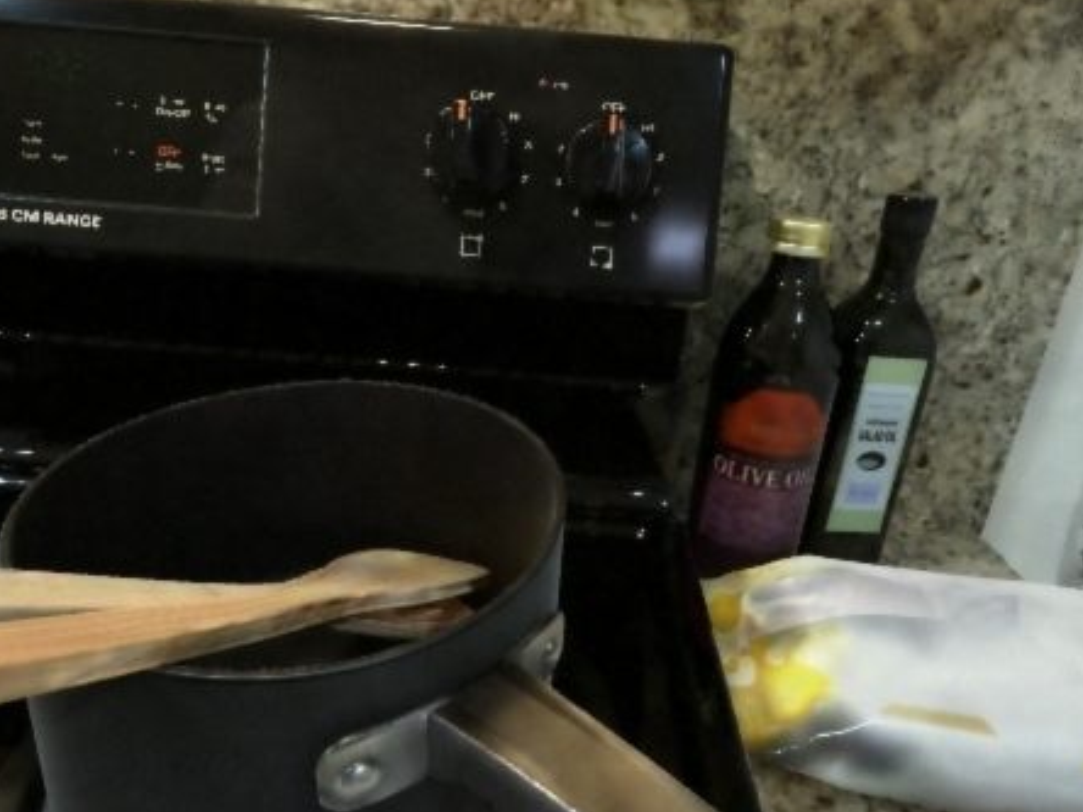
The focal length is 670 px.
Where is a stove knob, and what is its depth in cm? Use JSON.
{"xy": [467, 135], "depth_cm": 34.2}
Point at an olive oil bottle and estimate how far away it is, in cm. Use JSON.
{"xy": [762, 359], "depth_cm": 40.6}
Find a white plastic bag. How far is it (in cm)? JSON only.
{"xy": [813, 664], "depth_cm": 33.6}
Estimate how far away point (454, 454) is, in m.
0.312
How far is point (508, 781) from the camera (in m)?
0.152
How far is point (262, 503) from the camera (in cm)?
31.3
